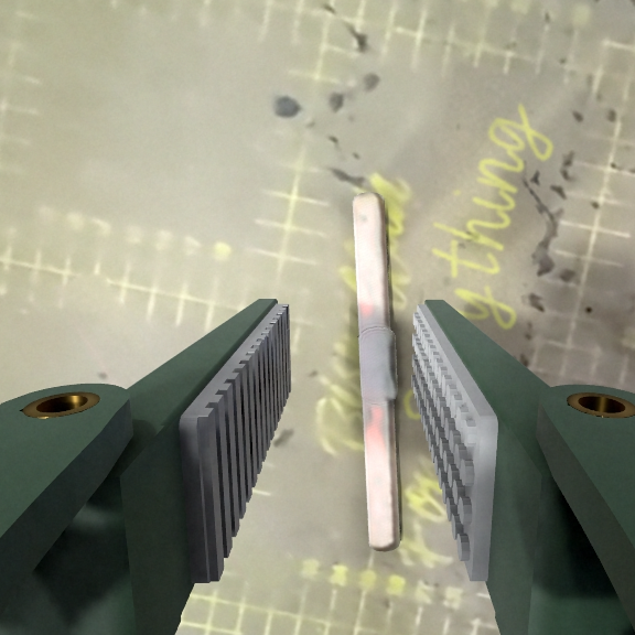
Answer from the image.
the wooden stick len (cm):
12
the wooden stick depth from viewpoint (cm):
17
